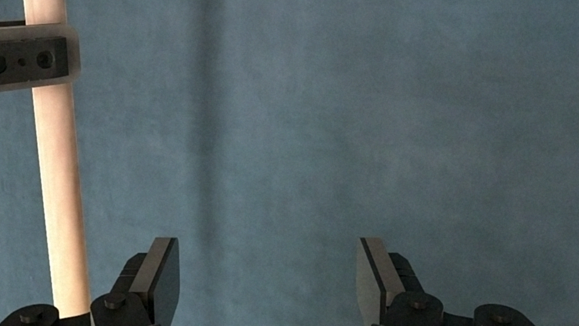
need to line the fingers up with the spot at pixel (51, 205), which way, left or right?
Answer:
left
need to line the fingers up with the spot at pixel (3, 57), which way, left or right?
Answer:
left
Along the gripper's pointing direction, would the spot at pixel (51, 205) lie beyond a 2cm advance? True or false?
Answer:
true
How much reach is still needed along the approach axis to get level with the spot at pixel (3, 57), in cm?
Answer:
2.3cm
